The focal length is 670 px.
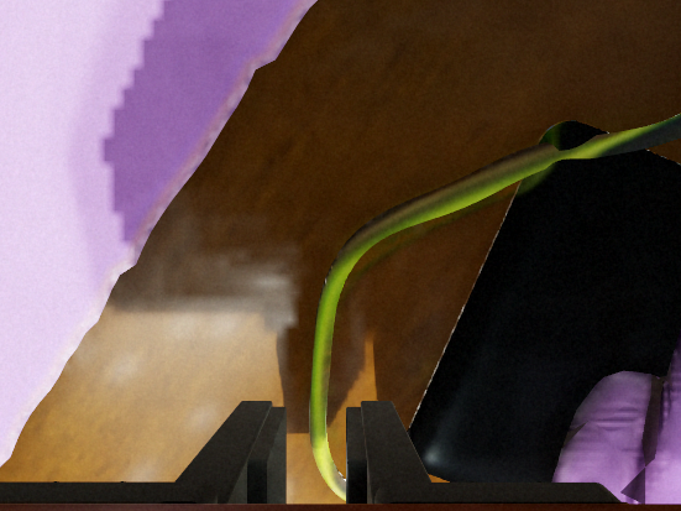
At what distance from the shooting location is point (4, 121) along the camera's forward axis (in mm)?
139

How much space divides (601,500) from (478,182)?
0.075 m

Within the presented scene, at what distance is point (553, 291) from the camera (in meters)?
0.143

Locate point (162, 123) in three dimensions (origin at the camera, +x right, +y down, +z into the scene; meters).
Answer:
(-0.037, -0.028, 0.139)

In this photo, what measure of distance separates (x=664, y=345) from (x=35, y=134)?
0.469ft

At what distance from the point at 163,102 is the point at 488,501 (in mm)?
102

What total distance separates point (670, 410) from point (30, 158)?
136mm

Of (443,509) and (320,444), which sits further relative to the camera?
(320,444)

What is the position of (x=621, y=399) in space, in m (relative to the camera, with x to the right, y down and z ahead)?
(0.058, 0.030, 0.139)

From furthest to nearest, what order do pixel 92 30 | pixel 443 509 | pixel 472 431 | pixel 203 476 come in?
pixel 472 431 → pixel 92 30 → pixel 203 476 → pixel 443 509

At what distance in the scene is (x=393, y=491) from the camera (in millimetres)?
76

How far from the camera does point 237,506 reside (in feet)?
0.208

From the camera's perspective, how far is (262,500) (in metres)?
0.103

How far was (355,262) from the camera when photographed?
145 mm

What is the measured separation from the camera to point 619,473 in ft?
0.434

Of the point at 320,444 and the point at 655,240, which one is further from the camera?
the point at 320,444

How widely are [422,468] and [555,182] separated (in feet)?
0.220

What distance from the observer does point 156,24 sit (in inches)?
5.23

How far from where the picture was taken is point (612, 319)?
14.5 centimetres

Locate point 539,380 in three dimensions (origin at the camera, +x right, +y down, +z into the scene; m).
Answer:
(0.045, 0.028, 0.151)

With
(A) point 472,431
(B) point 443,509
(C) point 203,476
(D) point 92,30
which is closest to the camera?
(B) point 443,509

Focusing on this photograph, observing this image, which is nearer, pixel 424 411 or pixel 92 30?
pixel 92 30
